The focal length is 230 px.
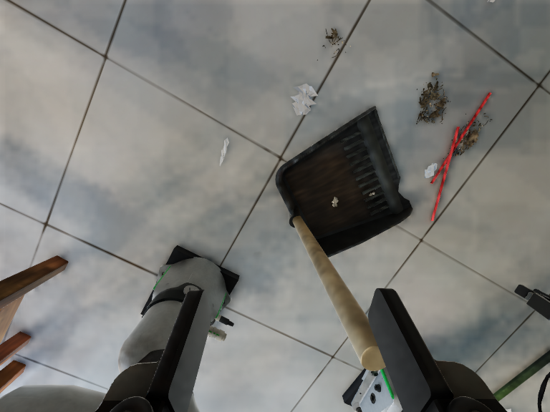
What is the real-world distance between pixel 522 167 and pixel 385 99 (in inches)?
14.37

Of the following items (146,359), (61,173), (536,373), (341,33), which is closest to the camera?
(146,359)

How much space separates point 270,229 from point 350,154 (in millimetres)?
250

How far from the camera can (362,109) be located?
48.4 cm

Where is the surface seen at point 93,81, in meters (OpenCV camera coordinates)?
(-0.369, -0.254, 0.461)

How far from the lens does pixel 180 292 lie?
428 mm

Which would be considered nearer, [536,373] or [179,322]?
[179,322]

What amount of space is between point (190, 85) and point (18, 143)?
39.4 cm

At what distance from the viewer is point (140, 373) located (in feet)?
0.23

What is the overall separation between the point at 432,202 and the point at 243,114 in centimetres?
48.1

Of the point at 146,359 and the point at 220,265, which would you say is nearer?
the point at 146,359

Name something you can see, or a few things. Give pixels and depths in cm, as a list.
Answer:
- brown wooden furniture [21,281]: 45.5 cm
- broom [510,388]: 65.8 cm
- dark grey dustpan [359,154]: 50.4 cm

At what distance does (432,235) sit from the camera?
1.829 ft

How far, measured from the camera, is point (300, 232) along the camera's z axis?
36.7 centimetres

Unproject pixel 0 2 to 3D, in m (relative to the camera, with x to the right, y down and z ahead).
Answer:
(-0.516, -0.383, 0.426)

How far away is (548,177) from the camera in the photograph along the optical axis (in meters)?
0.53

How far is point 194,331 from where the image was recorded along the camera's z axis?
82mm

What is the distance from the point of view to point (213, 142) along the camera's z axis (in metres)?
0.49
